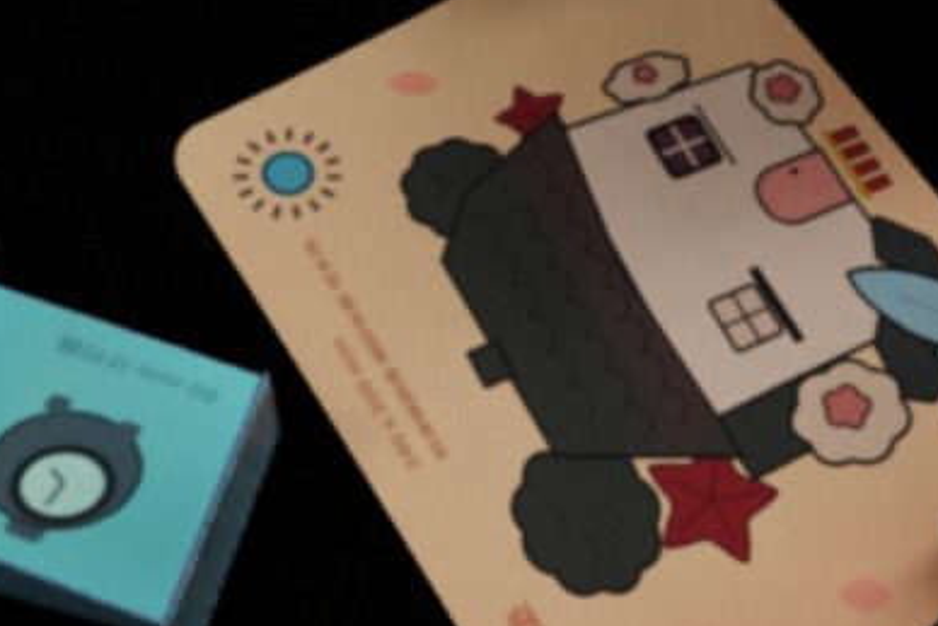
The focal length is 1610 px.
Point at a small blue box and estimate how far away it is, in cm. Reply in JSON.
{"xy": [56, 416], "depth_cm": 42.6}
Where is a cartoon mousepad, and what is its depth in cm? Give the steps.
Pixel: (685, 385)
Opposite edges: (384, 508), (915, 170)
Span in the image = sqrt((915 - 384)^2 + (508 - 170)^2) = 629 px
Actual span: about 20.7 cm
Depth = focal length * actual span / span in the image = 1610 * 20.7 / 629 = 53.0 cm
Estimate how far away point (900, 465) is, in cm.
48.1
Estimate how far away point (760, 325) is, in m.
0.500
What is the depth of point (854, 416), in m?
0.487
